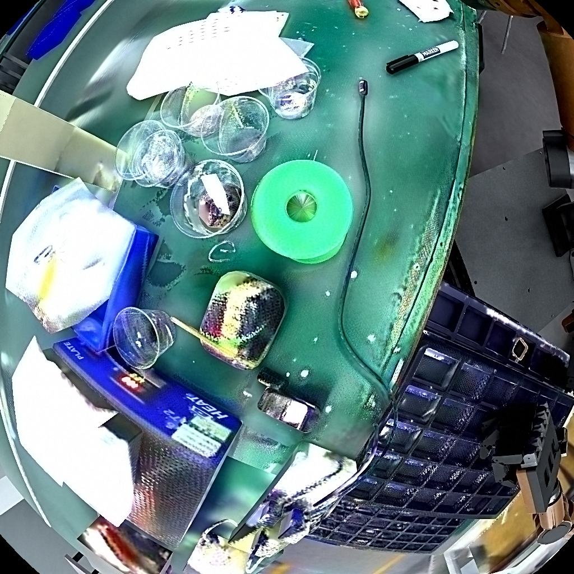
Q: In this photo, does the clear cup @ (192, 103) lie less than 10 cm from the point the shot was taken from? (Y/N)
A: N
Q: Farther one, the green spool @ (317, 204) or the dark cable @ (364, 83)?
A: the dark cable
Q: The dark cable @ (364, 83) is how far from the rounded mesh-textured box @ (257, 314)?
A: 29 cm
Q: please estimate depth for pixel (190, 429)
A: 23 cm
Q: What depth would a depth sensor at the camera report for the rounded mesh-textured box @ (257, 314)?
A: 25 cm
